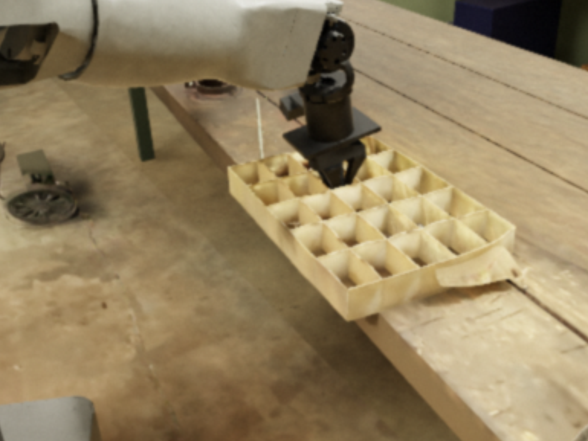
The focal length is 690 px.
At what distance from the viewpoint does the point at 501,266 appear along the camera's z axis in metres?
0.728

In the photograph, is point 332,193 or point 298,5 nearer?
point 298,5

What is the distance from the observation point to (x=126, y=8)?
0.517 meters

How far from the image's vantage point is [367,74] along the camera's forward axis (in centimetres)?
134.3

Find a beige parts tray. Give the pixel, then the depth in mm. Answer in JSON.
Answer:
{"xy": [455, 228], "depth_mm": 780}

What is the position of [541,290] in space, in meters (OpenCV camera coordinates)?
(0.253, 0.072, 0.727)

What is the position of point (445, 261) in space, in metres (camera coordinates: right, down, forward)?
(0.152, 0.041, 0.708)

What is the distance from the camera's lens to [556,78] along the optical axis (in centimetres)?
127.0

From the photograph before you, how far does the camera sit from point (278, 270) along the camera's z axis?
86.92 inches

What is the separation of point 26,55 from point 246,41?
0.206m

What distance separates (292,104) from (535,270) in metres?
0.358

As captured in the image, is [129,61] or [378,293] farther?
[378,293]

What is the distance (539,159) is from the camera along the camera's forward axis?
3.243 ft

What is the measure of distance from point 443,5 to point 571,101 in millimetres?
1431

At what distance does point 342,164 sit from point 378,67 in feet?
1.775

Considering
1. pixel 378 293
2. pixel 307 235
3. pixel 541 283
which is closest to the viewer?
pixel 378 293

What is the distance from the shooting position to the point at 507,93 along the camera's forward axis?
1215 millimetres

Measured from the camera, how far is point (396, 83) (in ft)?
4.232
